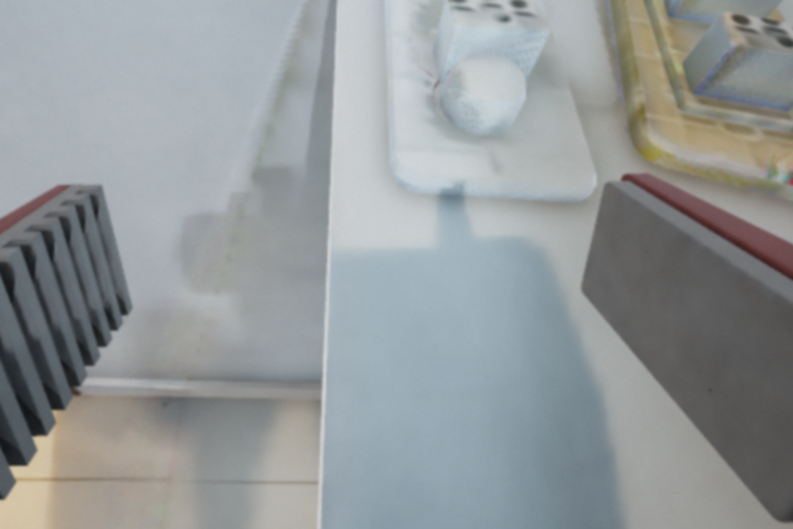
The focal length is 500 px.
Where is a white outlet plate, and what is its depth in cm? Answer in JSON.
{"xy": [504, 91], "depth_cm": 14.7}
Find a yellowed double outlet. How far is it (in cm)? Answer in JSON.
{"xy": [696, 55], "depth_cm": 16.6}
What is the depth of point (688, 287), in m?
0.05
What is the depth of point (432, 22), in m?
0.18
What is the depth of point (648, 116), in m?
0.16
